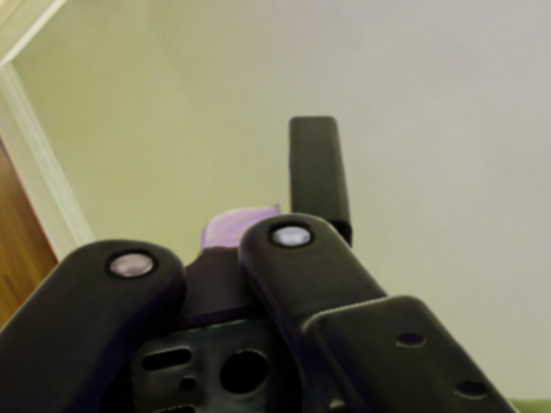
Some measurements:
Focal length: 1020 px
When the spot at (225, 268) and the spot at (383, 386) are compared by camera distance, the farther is the spot at (225, 268).
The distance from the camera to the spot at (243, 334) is 0.115 m.
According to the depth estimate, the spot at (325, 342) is 0.094 m from the camera.
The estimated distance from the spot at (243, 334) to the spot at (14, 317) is 0.025 m.
